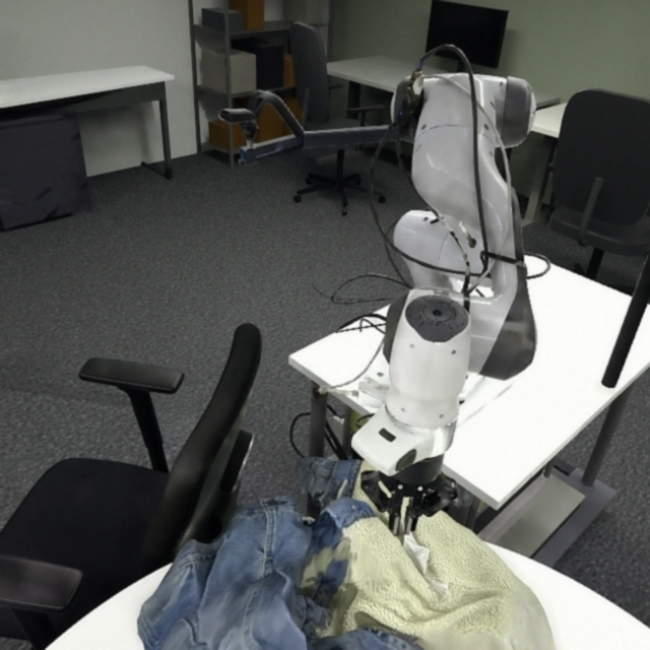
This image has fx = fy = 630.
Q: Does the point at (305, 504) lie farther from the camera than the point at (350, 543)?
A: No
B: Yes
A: B
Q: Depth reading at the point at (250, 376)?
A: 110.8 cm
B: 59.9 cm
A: A
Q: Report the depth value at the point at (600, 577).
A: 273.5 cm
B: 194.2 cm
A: B
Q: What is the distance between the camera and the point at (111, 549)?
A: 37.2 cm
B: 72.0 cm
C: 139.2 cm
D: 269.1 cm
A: C
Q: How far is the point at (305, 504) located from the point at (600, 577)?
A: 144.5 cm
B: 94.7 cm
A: B
